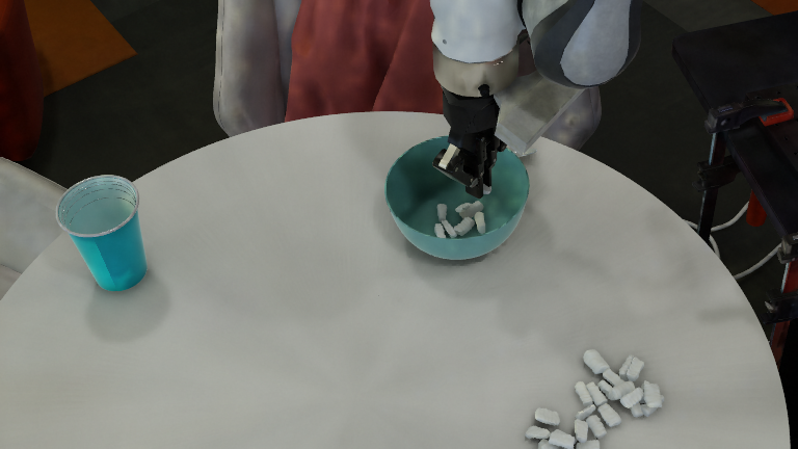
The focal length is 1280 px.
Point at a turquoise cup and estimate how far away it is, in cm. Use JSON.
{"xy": [100, 225], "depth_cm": 151.8}
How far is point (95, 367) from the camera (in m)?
1.44
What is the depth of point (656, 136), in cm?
268.3
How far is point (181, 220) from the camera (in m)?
1.58
